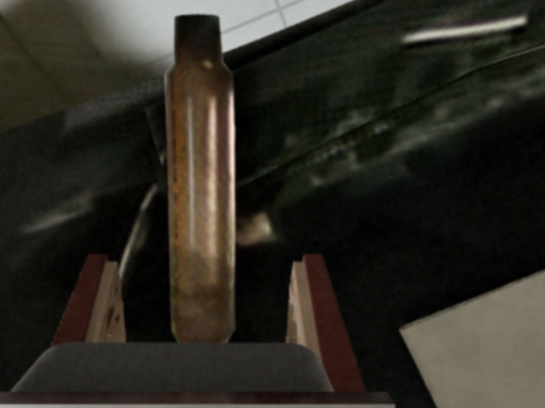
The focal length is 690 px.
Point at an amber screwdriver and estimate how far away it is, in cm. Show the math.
Position in the image: (195, 149)
Endpoints: (168, 178), (234, 178)
Span in the image = 234 - 168 = 66 px
True span ≈ 1.3 cm
Depth = focal length × true span / span in the image = 690 × 1.3 / 66 = 13.6 cm
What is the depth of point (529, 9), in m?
0.14
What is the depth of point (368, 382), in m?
0.16
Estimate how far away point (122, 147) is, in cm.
17.4
